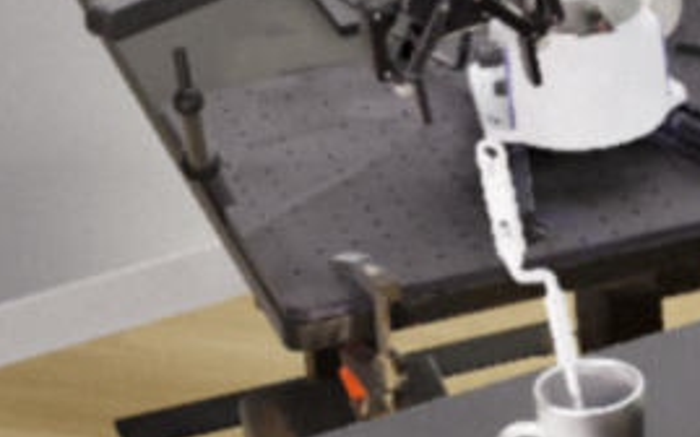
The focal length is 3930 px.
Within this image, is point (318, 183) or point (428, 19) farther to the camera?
point (318, 183)

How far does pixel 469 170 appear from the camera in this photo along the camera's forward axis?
3.540 metres

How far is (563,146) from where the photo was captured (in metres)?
3.453

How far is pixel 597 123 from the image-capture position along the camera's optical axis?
3.445 meters

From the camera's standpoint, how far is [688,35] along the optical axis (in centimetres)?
377.2

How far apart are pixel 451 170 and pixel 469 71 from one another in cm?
11.1

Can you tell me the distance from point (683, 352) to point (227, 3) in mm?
837

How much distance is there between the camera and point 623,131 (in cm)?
345.2

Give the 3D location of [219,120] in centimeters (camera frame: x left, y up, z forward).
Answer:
(12.2, 9.2, 369.5)

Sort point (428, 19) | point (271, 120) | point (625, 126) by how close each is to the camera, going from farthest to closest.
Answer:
point (271, 120), point (625, 126), point (428, 19)

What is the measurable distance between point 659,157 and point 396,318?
0.327m

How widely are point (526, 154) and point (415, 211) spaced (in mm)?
144

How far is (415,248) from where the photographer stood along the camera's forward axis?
3.405 m

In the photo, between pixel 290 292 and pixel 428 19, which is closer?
pixel 428 19

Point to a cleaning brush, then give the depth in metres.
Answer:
(495, 193), 2.937 metres

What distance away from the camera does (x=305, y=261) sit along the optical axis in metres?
3.403

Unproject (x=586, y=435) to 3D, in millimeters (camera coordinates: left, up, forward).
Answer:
(-180, -165, 2990)

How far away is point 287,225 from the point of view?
3.473 metres
